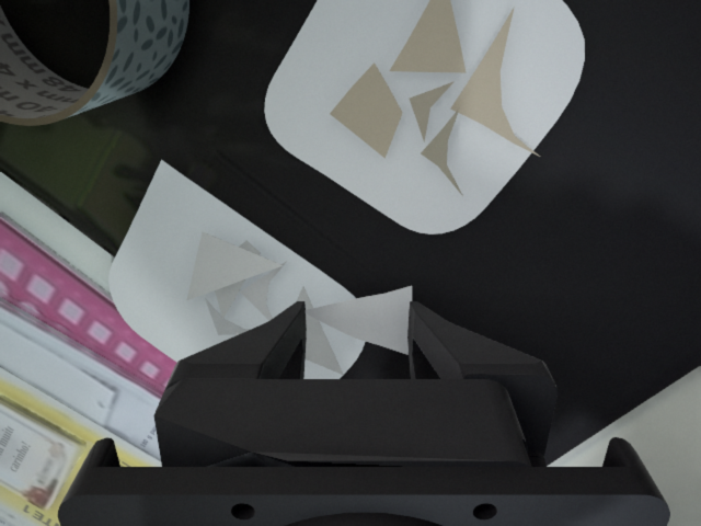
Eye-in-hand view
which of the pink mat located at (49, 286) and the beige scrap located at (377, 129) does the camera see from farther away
pink mat
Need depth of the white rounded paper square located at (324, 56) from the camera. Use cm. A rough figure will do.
19
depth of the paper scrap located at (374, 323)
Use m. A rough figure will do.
0.20
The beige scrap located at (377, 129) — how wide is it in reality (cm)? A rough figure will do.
2
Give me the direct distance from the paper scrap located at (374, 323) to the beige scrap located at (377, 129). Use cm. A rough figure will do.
7
